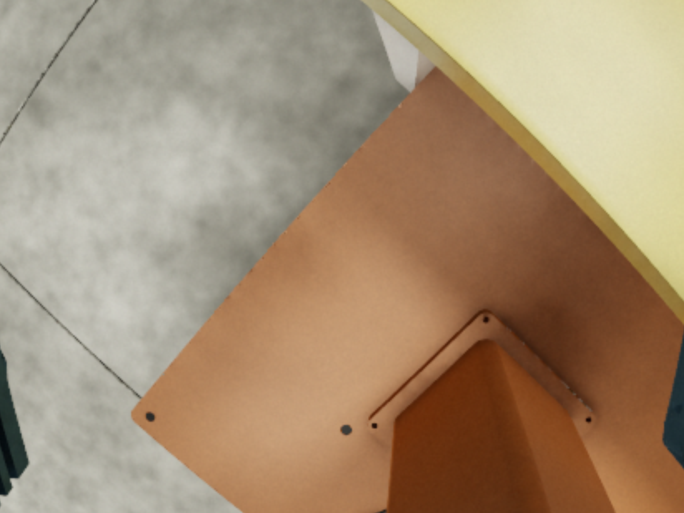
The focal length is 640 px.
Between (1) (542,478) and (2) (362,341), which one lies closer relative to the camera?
(1) (542,478)

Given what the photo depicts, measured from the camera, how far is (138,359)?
0.946m

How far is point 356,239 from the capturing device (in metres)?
0.612

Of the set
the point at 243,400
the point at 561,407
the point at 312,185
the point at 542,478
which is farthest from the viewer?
the point at 312,185

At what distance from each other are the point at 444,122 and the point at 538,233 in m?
0.139

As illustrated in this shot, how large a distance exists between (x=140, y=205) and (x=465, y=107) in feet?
1.711

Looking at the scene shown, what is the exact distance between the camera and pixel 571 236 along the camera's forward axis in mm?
587

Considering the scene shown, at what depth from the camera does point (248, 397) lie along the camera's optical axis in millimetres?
660

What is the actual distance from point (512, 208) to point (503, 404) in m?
0.207

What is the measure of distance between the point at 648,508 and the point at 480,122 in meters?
0.476

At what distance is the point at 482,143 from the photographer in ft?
1.901

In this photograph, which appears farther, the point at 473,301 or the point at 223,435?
the point at 223,435

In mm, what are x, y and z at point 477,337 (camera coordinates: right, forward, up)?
(132, 606, -78)

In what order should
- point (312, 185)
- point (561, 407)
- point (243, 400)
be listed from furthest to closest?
point (312, 185) > point (243, 400) > point (561, 407)

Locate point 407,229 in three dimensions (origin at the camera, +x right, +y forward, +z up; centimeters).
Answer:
(6.2, 60.4, 2.5)

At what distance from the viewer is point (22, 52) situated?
0.863 meters

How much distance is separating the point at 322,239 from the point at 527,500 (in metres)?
0.345

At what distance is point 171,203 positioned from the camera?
0.888 metres

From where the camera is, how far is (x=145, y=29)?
839 millimetres

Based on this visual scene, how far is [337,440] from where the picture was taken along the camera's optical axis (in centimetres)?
65.9

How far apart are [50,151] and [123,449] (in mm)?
497

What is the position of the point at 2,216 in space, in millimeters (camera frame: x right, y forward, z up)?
(-544, 922, 71)

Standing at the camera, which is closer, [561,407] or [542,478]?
[542,478]
